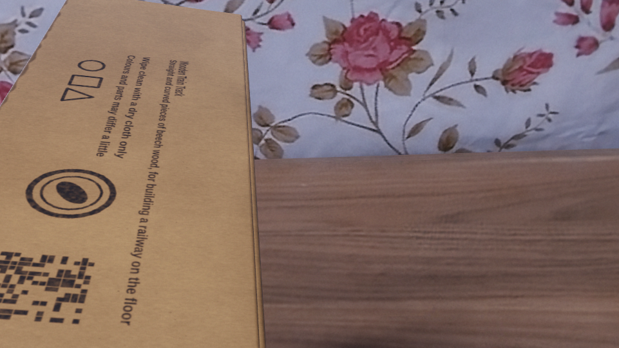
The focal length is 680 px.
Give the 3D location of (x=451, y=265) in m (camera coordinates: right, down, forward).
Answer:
(0.092, 0.059, 0.441)

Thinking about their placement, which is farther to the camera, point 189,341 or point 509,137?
point 509,137

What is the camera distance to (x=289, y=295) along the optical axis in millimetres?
421

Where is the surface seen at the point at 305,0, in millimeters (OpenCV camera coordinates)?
(-3, -127, 498)

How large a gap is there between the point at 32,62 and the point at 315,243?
29.6 centimetres

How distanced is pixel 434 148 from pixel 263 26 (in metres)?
0.18

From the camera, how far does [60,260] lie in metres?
0.12

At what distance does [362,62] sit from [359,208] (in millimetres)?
116

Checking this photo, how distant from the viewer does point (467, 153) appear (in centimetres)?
55.6

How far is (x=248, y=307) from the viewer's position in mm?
122

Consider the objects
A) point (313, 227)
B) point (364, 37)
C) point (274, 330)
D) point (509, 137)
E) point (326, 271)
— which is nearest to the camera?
point (274, 330)

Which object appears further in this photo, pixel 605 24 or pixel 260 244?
pixel 605 24

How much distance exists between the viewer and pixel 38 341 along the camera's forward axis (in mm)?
107

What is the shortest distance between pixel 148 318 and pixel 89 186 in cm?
4.1

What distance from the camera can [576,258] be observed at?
0.44 meters

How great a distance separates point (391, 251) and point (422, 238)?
2.6 centimetres

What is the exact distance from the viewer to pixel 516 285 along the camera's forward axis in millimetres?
424

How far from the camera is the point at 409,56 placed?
0.53m

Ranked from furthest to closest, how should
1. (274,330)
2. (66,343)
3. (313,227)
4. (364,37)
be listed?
(364,37) > (313,227) > (274,330) > (66,343)

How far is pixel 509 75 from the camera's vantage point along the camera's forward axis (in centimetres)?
54.4

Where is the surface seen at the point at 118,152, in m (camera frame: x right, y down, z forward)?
(-0.044, -0.005, 0.158)

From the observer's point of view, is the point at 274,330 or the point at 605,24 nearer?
the point at 274,330

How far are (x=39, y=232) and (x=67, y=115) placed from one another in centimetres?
4.7
